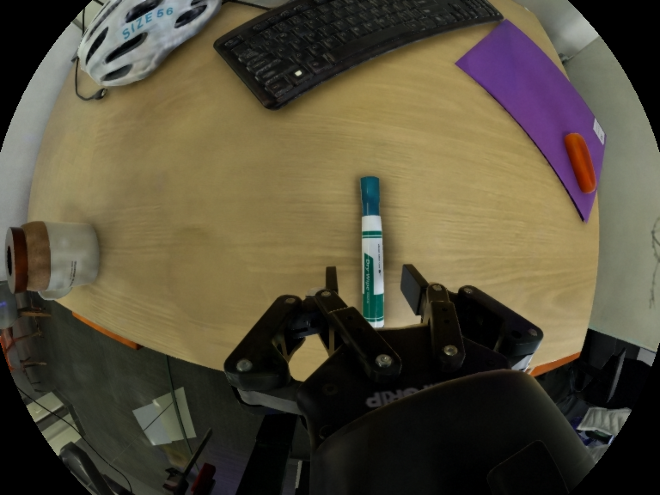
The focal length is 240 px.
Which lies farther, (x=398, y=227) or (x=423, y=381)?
(x=398, y=227)

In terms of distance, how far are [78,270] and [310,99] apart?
0.34 metres

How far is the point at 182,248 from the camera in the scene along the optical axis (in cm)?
20.9

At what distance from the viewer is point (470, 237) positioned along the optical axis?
0.671 ft

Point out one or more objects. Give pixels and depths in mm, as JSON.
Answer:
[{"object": "purple folder", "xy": [491, 63], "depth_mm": 195}, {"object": "green marker", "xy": [373, 245], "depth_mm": 188}]

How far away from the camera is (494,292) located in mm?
205

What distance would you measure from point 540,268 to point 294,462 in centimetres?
149.6

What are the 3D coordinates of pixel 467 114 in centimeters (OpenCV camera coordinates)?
(15.3, -14.7, 20.2)

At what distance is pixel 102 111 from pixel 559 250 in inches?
27.58

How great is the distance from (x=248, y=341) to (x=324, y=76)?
231 mm

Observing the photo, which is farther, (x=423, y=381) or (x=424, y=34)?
(x=424, y=34)

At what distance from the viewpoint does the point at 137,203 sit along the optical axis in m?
0.21

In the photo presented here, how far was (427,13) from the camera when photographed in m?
0.18

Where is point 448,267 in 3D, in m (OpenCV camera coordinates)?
(0.112, 0.019, 0.205)

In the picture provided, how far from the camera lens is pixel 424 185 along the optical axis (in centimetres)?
20.5

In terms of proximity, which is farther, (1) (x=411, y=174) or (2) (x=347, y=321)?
(1) (x=411, y=174)

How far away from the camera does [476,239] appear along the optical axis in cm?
20.5

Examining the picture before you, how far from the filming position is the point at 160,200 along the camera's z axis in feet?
0.68
